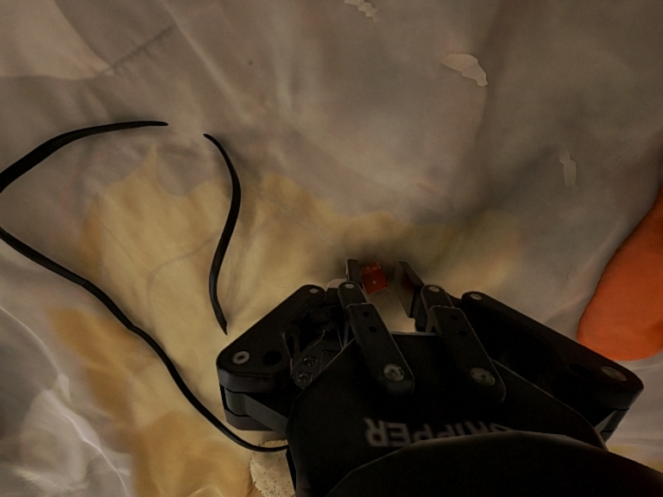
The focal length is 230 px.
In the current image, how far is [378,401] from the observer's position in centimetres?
6.5

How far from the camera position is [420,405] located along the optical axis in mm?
64

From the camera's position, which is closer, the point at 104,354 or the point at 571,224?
the point at 571,224

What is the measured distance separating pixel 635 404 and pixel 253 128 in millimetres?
400

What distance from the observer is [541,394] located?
0.069 metres

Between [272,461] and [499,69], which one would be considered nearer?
[499,69]

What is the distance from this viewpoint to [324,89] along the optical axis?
134mm

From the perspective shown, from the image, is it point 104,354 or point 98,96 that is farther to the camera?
point 104,354

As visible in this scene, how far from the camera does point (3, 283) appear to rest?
0.168 m

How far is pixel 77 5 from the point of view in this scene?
11.5cm

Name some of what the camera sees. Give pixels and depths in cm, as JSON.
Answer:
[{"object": "red die", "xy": [374, 284], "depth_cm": 16.5}]

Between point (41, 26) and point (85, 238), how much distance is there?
11.9 centimetres

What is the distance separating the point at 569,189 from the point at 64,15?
0.278m

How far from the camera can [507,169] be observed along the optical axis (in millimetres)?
135

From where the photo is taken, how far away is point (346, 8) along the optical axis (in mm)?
118

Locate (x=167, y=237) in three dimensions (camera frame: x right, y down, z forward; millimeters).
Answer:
(-115, -8, 164)

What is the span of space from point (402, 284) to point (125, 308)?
21.8 centimetres

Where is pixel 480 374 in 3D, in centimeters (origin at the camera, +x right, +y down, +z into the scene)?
(4.2, 3.6, 6.6)
